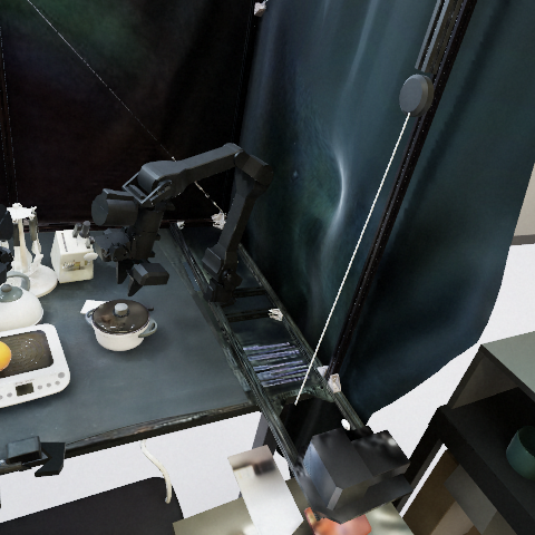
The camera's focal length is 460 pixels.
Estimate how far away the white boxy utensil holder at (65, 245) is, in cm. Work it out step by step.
Real size ~ 13.2 cm
Opposite edges: (69, 229), (74, 280)
Size in pixels = sqrt((74 - 69)**2 + (280 - 229)**2) = 51 px
Distance from the camera = focal length * real size / size in pixels = 460 * 13.2 / 51 = 119.1 cm
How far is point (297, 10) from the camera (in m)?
1.069
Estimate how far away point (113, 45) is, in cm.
114.1
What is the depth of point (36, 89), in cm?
112.0
